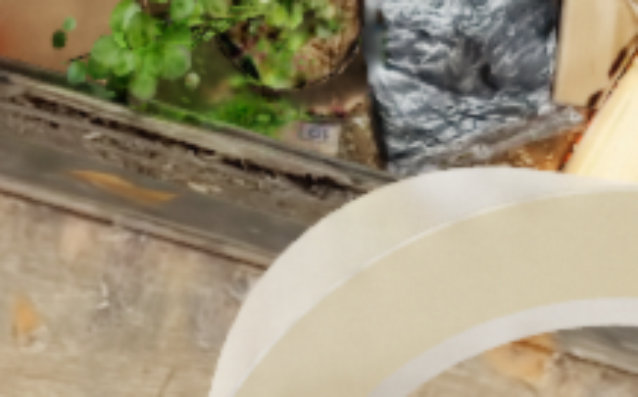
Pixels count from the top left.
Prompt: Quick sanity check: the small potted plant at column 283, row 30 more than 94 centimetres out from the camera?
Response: no

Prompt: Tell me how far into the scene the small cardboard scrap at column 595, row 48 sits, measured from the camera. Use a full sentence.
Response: The camera depth at the small cardboard scrap at column 595, row 48 is 48.9 centimetres.

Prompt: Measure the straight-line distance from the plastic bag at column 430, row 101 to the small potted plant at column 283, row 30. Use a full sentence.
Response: The distance separating the plastic bag at column 430, row 101 and the small potted plant at column 283, row 30 is roughly 15.5 centimetres.

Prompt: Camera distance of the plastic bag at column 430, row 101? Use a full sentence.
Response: The plastic bag at column 430, row 101 lies at roughly 48.5 centimetres from the camera.

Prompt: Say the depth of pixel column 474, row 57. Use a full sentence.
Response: Pixel column 474, row 57 lies at roughly 47.5 centimetres from the camera.

